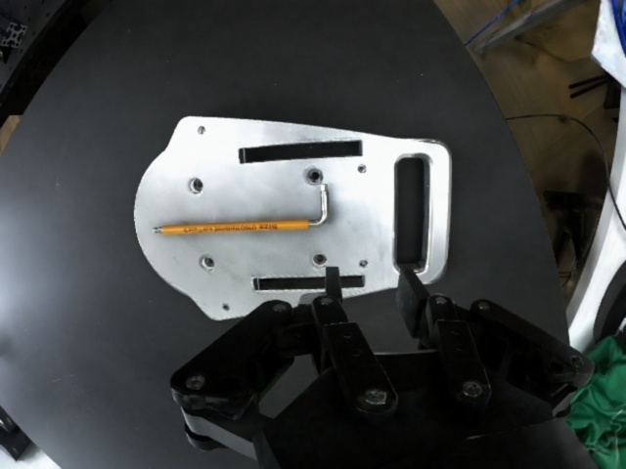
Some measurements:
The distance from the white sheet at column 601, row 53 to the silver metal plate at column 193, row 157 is 19.3 inches.
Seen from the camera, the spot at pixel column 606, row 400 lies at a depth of 9.6 inches.
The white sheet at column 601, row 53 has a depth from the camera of 8.7 inches.
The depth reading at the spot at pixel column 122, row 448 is 16.5 inches.
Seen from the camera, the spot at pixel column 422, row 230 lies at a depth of 10.5 inches.
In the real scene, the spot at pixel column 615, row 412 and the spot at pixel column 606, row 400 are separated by 1.7 inches, point to point.
